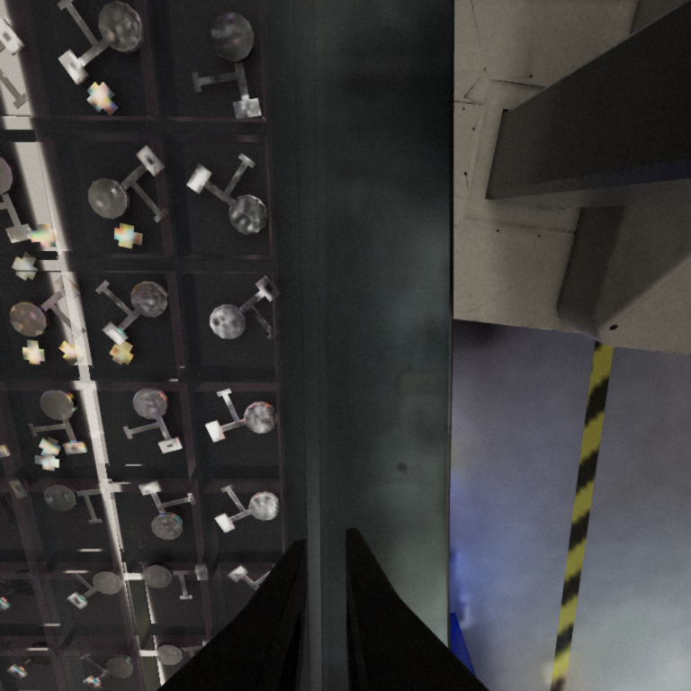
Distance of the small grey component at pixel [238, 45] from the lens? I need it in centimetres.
about 12.6 cm
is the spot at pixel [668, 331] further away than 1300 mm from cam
no
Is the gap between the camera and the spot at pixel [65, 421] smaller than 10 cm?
no
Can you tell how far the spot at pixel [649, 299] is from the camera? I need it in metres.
about 0.526 m
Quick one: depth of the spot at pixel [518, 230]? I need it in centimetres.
about 64.6 cm
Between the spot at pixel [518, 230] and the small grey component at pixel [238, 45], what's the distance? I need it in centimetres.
about 60.6 cm
